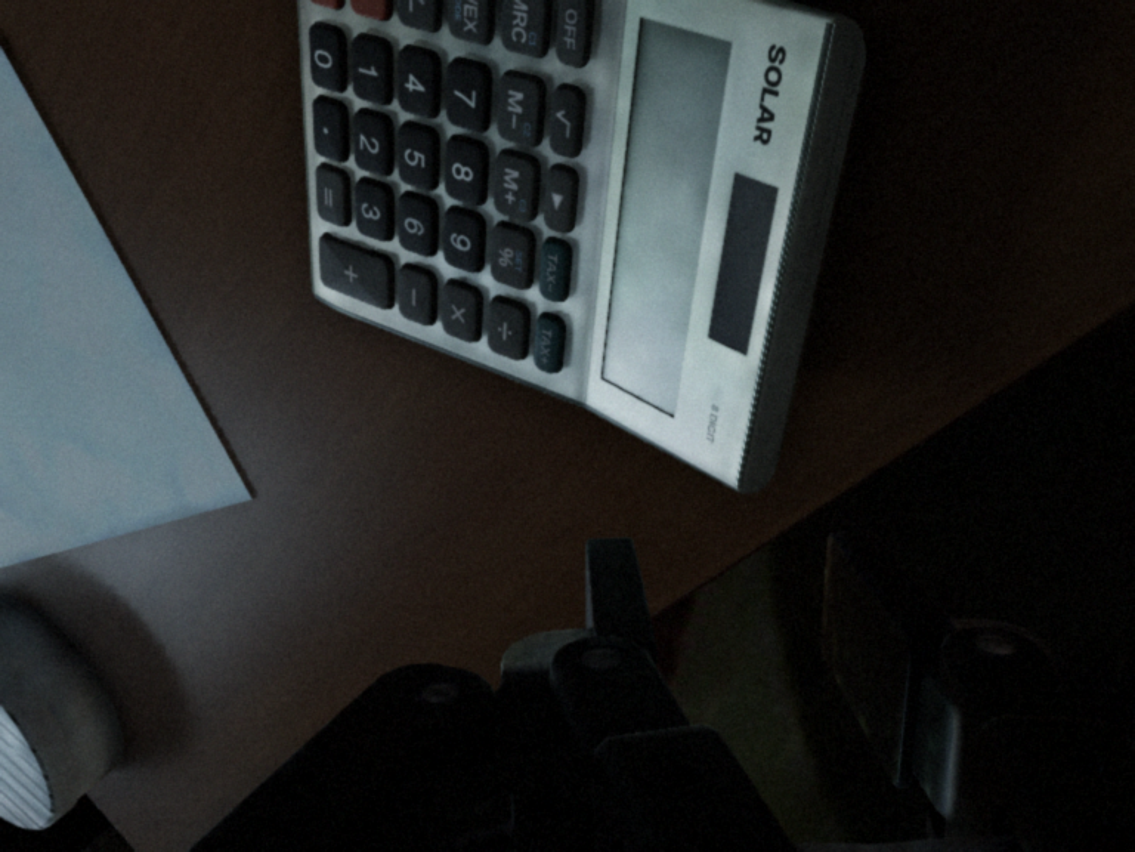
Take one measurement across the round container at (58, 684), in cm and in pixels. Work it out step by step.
Physical size: about 9.4 cm
Opposite edges: (13, 596), (108, 773)
Apparent size = sqrt((108 - 13)^2 + (773 - 596)^2) = 201 px
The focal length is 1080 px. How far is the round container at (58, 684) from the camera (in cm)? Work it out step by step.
Depth = focal length * physical size / apparent size = 1080 * 9.4 / 201 = 50.5 cm
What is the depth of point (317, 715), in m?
0.413
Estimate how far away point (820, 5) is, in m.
0.209
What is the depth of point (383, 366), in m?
0.313
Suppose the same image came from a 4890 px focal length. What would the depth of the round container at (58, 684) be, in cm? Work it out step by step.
Depth = focal length * physical size / apparent size = 4890 * 9.4 / 201 = 228.7 cm
